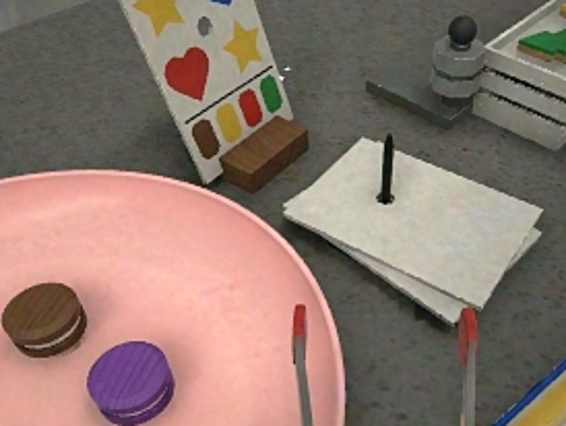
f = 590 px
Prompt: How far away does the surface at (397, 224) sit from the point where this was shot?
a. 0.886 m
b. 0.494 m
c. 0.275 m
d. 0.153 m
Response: c

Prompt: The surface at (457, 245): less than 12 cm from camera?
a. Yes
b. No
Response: b

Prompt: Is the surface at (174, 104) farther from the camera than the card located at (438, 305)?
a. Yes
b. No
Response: a

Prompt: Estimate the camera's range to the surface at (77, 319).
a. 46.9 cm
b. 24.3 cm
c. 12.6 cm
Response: b

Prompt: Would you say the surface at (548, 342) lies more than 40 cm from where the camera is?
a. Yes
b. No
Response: b

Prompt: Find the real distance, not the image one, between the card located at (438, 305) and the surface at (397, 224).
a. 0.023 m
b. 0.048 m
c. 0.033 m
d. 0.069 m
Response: b

